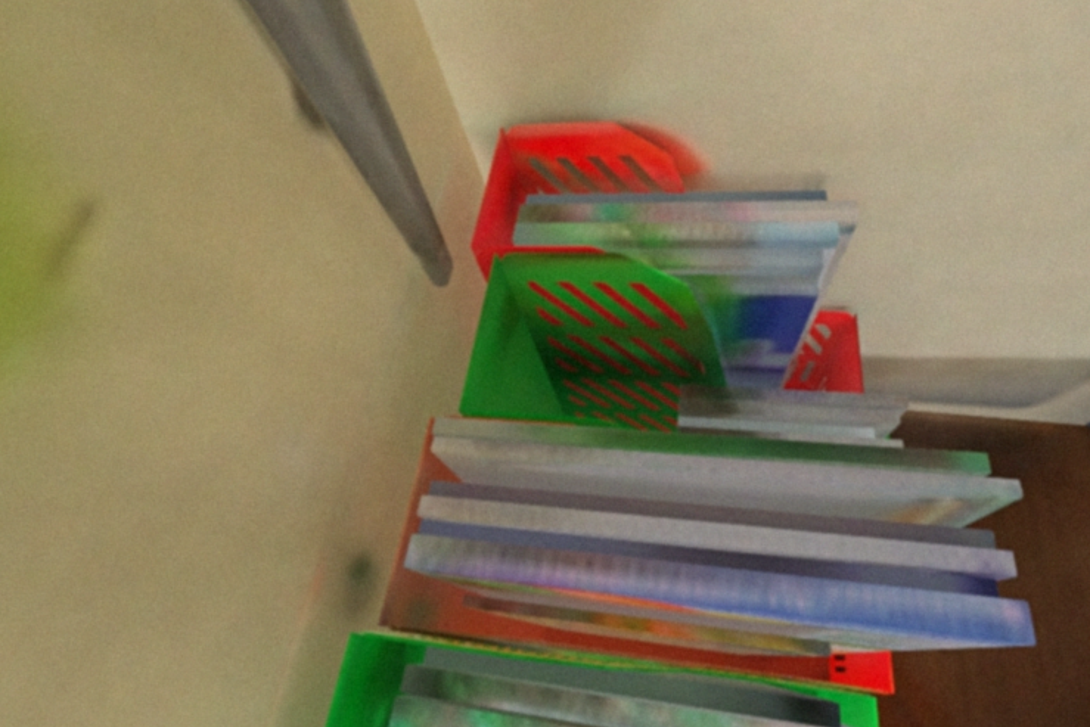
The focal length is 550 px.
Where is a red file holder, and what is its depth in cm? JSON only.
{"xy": [601, 137], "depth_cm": 33.6}
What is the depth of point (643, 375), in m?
0.405
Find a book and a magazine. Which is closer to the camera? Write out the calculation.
Book: at (810, 210), depth ~ 33.3 cm
Magazine: at (727, 640), depth ~ 23.8 cm
Depths: 23.8 < 33.3
Closer: magazine
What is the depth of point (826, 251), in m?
0.331
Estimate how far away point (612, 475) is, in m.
0.250
